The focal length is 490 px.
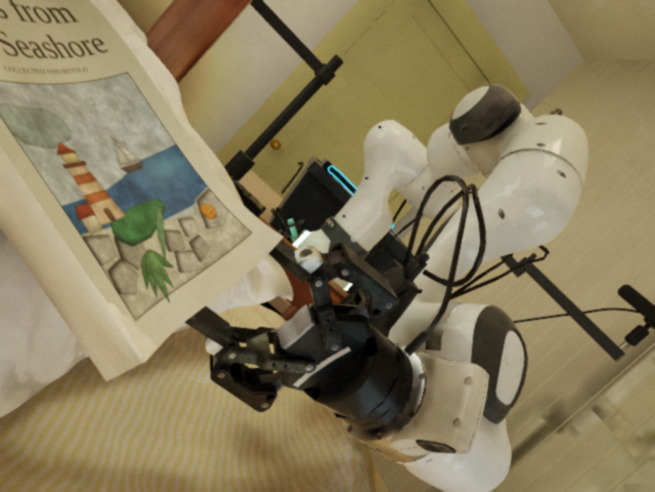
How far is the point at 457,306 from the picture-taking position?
1.615ft

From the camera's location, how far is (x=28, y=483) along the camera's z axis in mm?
299

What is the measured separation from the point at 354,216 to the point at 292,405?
53.5 cm

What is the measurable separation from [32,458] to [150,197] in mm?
193

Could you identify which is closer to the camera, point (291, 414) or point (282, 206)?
point (291, 414)

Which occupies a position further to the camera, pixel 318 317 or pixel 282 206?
pixel 282 206

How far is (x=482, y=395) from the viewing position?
363mm

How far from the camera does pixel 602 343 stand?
1049 mm

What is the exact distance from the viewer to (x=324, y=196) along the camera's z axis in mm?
1299

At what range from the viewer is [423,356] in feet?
1.340

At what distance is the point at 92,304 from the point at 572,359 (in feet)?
6.000

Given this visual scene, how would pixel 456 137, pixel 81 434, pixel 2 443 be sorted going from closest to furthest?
pixel 2 443
pixel 81 434
pixel 456 137

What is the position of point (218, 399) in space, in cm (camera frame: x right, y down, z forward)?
(-11.5, 16.1, 51.6)

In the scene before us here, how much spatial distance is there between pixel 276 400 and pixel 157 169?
37.8 cm

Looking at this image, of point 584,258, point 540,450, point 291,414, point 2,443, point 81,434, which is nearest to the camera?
point 2,443

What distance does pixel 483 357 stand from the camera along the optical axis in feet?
1.458

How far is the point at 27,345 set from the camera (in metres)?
0.263

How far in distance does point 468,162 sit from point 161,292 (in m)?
0.736

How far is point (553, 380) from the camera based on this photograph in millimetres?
1721

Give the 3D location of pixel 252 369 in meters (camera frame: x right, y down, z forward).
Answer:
(-0.060, 0.098, 0.389)

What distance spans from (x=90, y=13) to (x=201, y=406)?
0.357 meters

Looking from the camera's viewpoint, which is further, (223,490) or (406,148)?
(406,148)

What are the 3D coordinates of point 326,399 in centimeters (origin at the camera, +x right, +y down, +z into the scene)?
(0.0, 11.5, 36.9)
